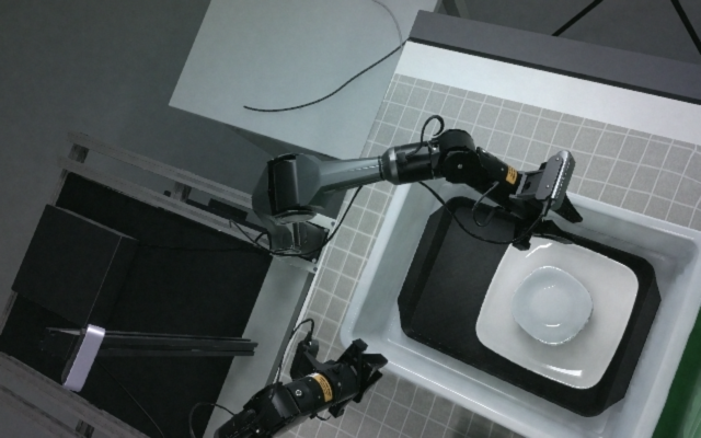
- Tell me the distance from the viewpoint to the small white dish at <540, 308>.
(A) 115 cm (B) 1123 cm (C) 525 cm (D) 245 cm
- A
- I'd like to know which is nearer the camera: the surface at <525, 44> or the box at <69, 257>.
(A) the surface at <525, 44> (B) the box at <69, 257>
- A
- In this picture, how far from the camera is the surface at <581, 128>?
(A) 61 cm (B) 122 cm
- B
